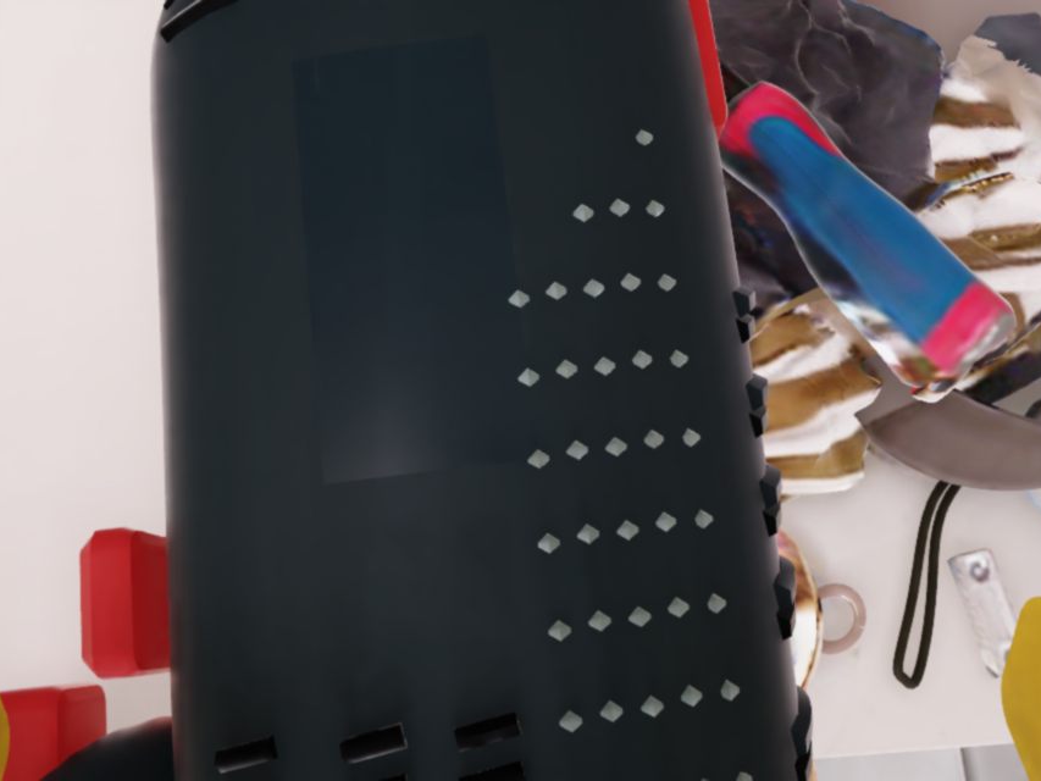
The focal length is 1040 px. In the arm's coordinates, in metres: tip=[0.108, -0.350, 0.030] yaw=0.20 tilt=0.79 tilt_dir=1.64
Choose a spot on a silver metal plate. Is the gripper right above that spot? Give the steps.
Silver metal plate: at (986, 626)
Spot straight below the gripper: (485, 661)
Offset right in the picture ~ 0.220 m
Offset up in the picture ~ 0.002 m
Picture right, in the arm's axes = (cos(yaw), sin(yaw)) = (cos(0.20), sin(0.20)) = (0.980, 0.199)
Picture up, in the arm's axes = (-sin(yaw), cos(yaw)) = (-0.199, 0.980)
Move = offset right * picture right + offset up * picture up = 0.220 * (0.980, 0.199) + 0.002 * (-0.199, 0.980) = (0.215, 0.046) m
New position = tip + move = (0.108, -0.350) + (0.215, 0.046) = (0.323, -0.304) m
Distance to move = sqrt(0.215**2 + 0.046**2) = 0.220 m
Lined up (within 0.02 m)? 0.220 >= 0.02, so no
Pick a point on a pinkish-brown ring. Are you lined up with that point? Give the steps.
Pinkish-brown ring: at (825, 592)
Spot straight below the gripper: (485, 661)
Offset right in the picture ~ 0.159 m
Offset up in the picture ~ 0.017 m
Picture right, in the arm's axes = (cos(yaw), sin(yaw)) = (cos(0.20), sin(0.20)) = (0.980, 0.199)
Picture up, in the arm's axes = (-sin(yaw), cos(yaw)) = (-0.199, 0.980)
Move = offset right * picture right + offset up * picture up = 0.159 * (0.980, 0.199) + 0.017 * (-0.199, 0.980) = (0.152, 0.048) m
New position = tip + move = (0.108, -0.350) + (0.152, 0.048) = (0.260, -0.302) m
Distance to move = sqrt(0.152**2 + 0.048**2) = 0.159 m
Lined up (within 0.02 m)? 0.159 >= 0.02, so no
